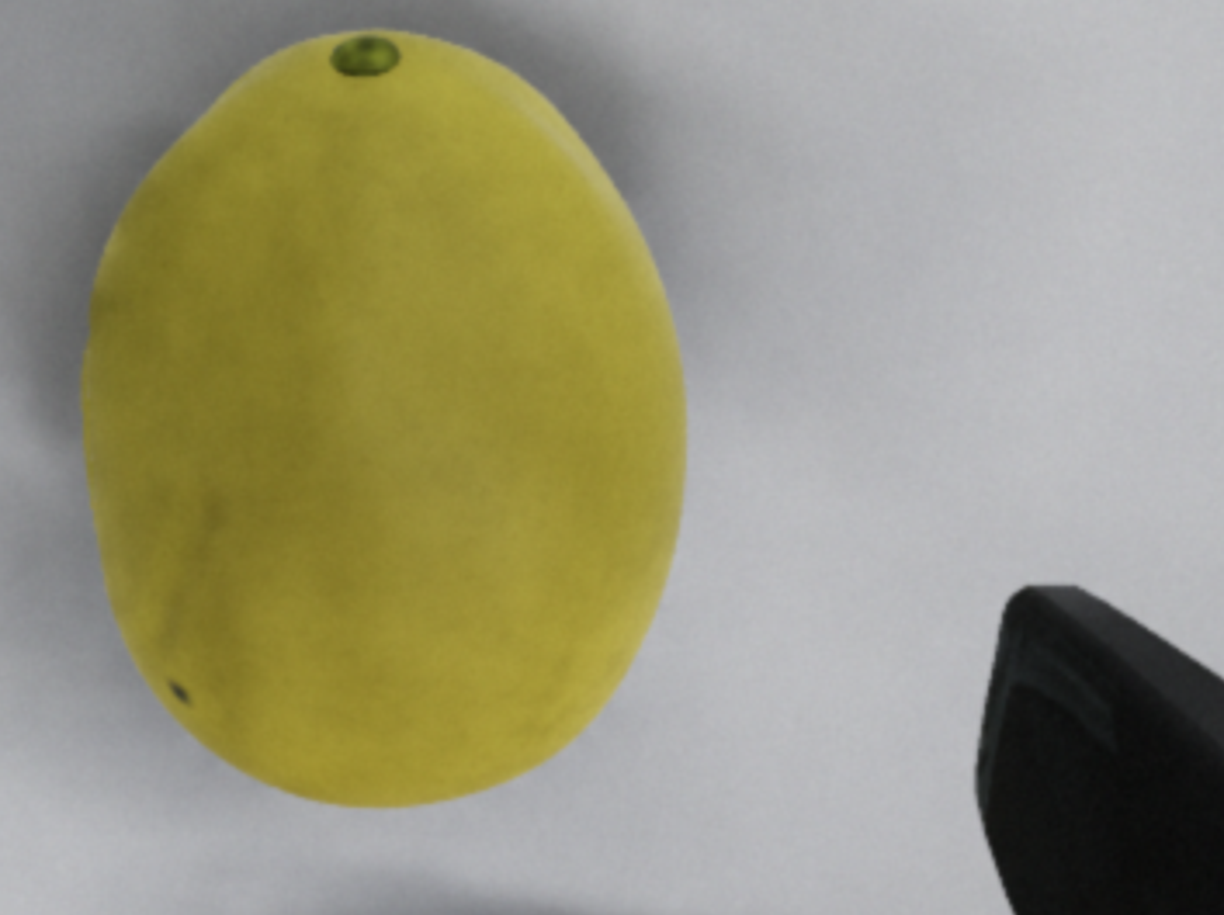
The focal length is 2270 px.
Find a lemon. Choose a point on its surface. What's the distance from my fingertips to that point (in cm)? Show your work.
Where the fingertips would meet: pixel (399, 704), depth ≈ 19.1 cm
Lemon: pixel (351, 421), depth ≈ 20.0 cm
Ahead = object depth - fingertip depth = 20.0 - 19.1 = 0.9 cm
Right of the fingertips ≈ -0.4 cm
Down from the fingertips ≈ -2.5 cm
Total distance = sqrt(ahead^2 + right^2 + down^2) = sqrt(0.9^2 + (-0.4)^2 + (-2.5)^2) = 2.7 cm
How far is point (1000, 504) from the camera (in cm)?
28.0
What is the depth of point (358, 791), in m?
0.231
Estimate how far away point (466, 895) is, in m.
0.324
